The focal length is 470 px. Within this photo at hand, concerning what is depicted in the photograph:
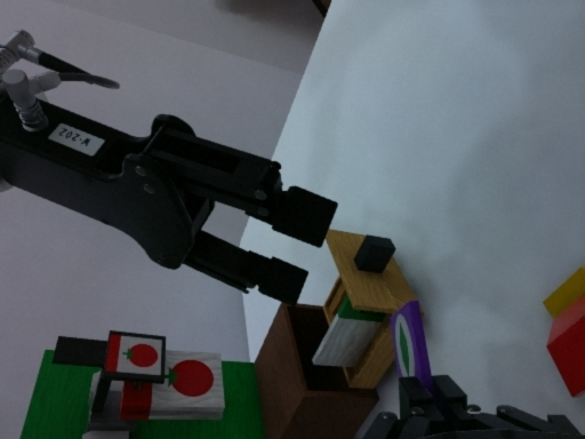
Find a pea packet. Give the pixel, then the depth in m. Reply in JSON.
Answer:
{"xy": [339, 344], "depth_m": 0.346}

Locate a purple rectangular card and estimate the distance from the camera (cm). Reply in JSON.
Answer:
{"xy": [411, 354], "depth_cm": 18.9}

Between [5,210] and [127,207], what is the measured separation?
0.670 metres

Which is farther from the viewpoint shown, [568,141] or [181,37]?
[181,37]

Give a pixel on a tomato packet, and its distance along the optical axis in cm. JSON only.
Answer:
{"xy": [191, 374], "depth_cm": 34.8}

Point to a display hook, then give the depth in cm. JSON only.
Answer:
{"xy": [143, 367], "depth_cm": 31.4}

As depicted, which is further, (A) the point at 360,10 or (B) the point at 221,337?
(B) the point at 221,337

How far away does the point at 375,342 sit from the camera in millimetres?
333

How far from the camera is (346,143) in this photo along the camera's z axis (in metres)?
0.500

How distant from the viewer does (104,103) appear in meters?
1.108

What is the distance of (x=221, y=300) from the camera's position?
76.1 cm

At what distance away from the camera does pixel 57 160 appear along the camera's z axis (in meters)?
0.191

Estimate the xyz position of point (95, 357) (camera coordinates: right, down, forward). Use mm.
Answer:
(-129, 90, 307)

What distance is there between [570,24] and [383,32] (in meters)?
0.229

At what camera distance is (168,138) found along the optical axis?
178mm

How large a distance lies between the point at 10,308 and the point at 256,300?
1.080 ft

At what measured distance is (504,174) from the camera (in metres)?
0.284

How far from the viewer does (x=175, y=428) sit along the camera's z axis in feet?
1.242

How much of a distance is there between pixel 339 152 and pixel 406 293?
0.722ft

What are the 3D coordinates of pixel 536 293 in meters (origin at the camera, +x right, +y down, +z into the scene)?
(0.129, 0.039, 0.249)

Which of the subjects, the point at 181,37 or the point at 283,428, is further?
the point at 181,37
